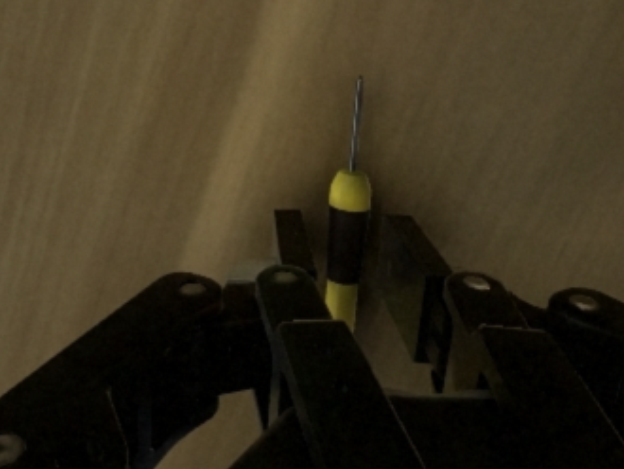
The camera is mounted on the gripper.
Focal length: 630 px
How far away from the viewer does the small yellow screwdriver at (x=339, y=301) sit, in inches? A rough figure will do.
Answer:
About 7 inches.
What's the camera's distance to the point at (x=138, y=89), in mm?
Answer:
About 157 millimeters.
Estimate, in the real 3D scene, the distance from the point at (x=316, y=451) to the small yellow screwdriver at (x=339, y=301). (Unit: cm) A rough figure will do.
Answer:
About 10 centimeters.
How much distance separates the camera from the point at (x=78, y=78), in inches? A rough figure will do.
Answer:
About 6 inches.
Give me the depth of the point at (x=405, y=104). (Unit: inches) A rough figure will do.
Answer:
About 7 inches.
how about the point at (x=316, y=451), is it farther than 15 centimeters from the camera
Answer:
No.
